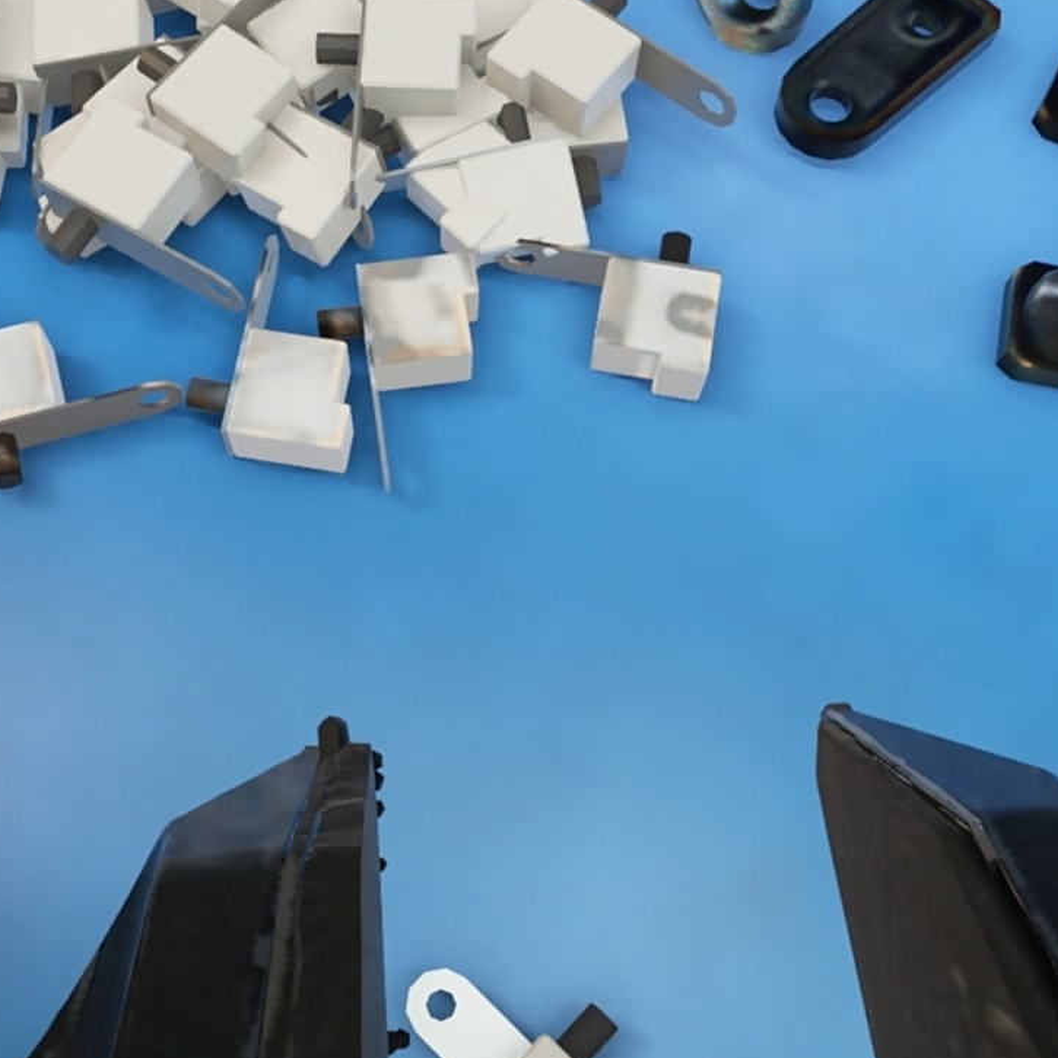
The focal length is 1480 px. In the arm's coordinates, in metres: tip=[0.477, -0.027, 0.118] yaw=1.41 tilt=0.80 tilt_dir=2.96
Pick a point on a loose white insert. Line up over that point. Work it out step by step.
Loose white insert: at (286, 383)
Where the gripper would land: (512, 908)
Gap right in the picture ≈ -0.031 m
Gap up in the picture ≈ 0.079 m
Picture right, in the arm's axes = (cos(yaw), sin(yaw)) = (cos(1.41), sin(1.41)) = (0.160, 0.987)
Picture up, in the arm's axes = (-sin(yaw), cos(yaw)) = (-0.987, 0.160)
Move = gap right × picture right + gap up × picture up = -0.031 × (0.160, 0.987) + 0.079 × (-0.987, 0.160) = (-0.083, -0.018) m
Target = tip + move = (0.477, -0.027) + (-0.083, -0.018) = (0.394, -0.045) m
Length of the move = √((-0.083)² + (-0.018)²) = 0.085 m
Lined up before the move (within 0.02 m)? 0.085 ≥ 0.02, so no
